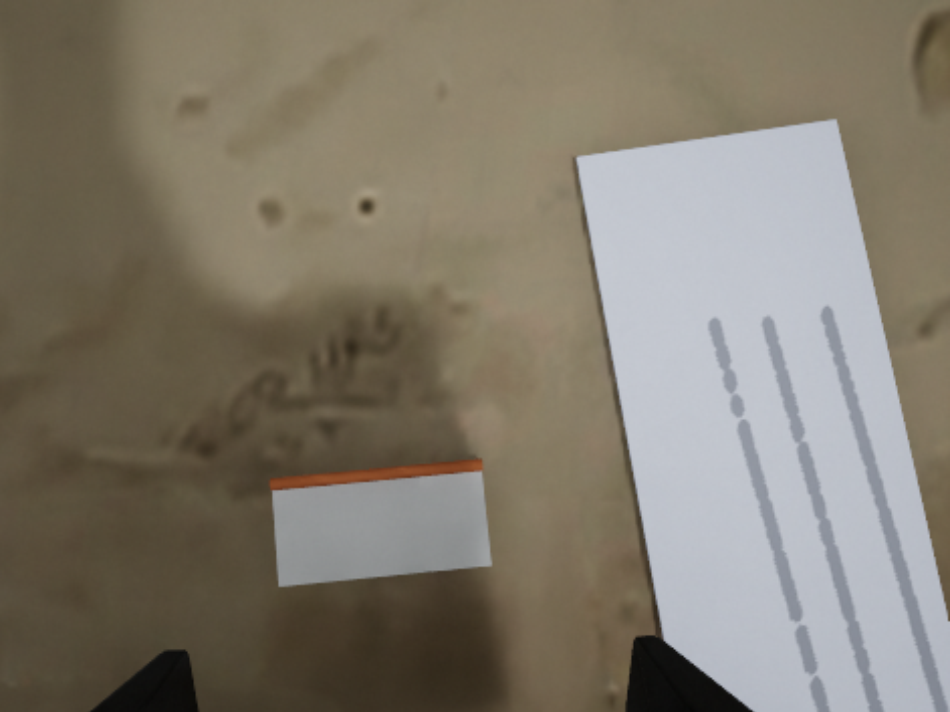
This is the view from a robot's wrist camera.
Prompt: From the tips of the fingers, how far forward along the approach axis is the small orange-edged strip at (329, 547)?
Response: Approx. 5.0 centimeters.

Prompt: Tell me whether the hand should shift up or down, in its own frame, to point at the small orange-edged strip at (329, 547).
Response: Down.

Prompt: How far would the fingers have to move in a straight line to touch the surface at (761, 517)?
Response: Approx. 8.5 centimeters.

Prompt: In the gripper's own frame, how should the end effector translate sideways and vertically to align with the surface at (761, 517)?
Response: 6.6 centimeters right, 1.1 centimeters down.

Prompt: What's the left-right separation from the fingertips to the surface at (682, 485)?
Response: 5.2 centimeters right.

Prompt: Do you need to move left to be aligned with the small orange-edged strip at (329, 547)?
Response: Yes.

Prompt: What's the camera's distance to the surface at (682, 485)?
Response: Approx. 16.1 centimeters.

